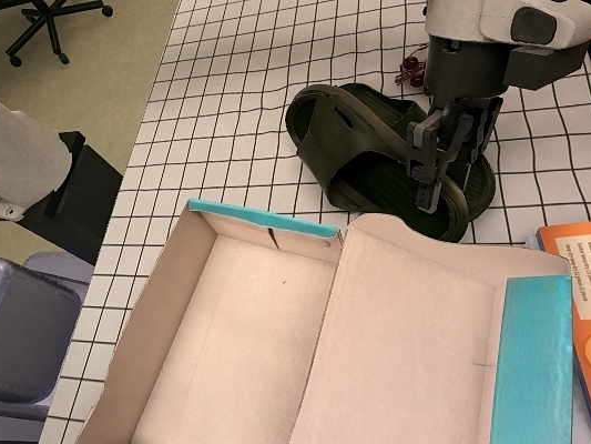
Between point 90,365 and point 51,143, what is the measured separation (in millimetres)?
385

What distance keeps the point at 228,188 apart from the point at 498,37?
40.8 centimetres

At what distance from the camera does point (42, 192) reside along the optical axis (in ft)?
2.326

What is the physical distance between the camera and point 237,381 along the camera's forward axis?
0.502 metres

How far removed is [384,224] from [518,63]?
17.8 centimetres

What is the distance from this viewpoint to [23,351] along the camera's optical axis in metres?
0.681

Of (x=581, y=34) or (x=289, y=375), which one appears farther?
(x=289, y=375)

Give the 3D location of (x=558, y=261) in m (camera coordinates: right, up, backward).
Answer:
(0.236, -0.036, -0.394)

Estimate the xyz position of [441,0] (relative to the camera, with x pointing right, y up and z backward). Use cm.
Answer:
(11.8, 17.9, -35.1)

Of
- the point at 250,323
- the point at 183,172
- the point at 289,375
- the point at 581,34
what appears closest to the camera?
the point at 581,34

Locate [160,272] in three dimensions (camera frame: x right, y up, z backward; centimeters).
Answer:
(-15.9, -5.9, -50.1)

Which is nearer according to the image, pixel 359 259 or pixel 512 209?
pixel 359 259

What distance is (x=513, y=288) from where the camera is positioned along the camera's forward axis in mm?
388

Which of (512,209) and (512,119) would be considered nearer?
(512,209)

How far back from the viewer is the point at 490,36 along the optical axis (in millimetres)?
339

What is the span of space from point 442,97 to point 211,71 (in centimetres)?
50.5

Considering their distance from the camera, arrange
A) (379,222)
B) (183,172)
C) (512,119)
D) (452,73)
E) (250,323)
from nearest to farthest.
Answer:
1. (452,73)
2. (379,222)
3. (250,323)
4. (512,119)
5. (183,172)

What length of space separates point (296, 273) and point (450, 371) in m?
0.208

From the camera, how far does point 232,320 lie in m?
0.540

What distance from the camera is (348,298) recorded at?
421mm

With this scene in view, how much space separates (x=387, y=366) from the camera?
0.411 metres

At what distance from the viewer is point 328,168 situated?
50.9cm

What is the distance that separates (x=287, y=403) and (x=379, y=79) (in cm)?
47.4
